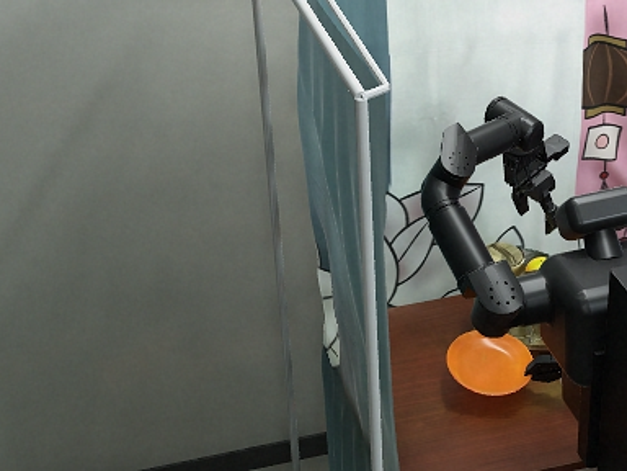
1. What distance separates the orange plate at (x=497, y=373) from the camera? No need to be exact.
3.1 m.
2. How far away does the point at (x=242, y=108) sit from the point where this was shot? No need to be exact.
3.5 m.
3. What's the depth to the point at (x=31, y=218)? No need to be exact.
3.5 m.
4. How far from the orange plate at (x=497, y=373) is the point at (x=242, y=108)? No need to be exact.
0.9 m.
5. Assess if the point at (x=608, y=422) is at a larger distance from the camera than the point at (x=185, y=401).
No.
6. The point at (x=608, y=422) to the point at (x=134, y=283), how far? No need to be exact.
1.5 m.
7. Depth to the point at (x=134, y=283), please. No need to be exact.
3.7 m.
